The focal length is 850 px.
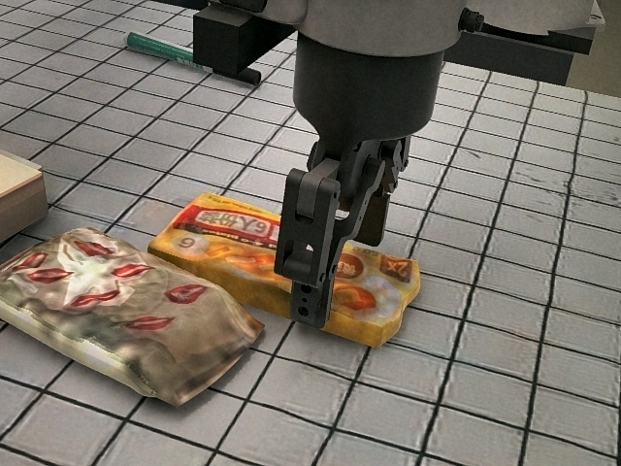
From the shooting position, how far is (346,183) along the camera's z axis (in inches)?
17.16

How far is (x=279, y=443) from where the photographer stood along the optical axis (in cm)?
42.0

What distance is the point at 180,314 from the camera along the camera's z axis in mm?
454

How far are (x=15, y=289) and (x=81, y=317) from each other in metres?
0.045

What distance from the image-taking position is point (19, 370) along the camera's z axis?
0.444 m

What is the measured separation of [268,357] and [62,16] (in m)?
0.538

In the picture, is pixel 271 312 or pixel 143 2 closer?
pixel 271 312

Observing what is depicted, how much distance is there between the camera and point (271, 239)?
0.530 meters

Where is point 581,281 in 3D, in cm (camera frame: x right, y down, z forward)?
(17.9, 3.2, 56.2)

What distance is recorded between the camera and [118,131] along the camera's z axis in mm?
673

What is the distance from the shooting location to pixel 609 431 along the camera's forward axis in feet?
1.471

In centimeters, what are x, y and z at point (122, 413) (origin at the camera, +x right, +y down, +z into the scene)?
(-9.3, 9.0, 42.6)

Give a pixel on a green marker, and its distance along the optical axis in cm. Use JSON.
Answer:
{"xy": [166, 52], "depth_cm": 79.2}

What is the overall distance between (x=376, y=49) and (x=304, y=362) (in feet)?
0.582

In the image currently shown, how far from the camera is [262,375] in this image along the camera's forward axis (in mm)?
459

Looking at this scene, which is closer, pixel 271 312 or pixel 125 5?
pixel 271 312

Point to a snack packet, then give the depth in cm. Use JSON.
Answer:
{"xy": [94, 278], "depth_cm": 47.0}

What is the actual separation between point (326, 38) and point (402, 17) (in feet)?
0.120

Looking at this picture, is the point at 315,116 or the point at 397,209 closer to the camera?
the point at 315,116
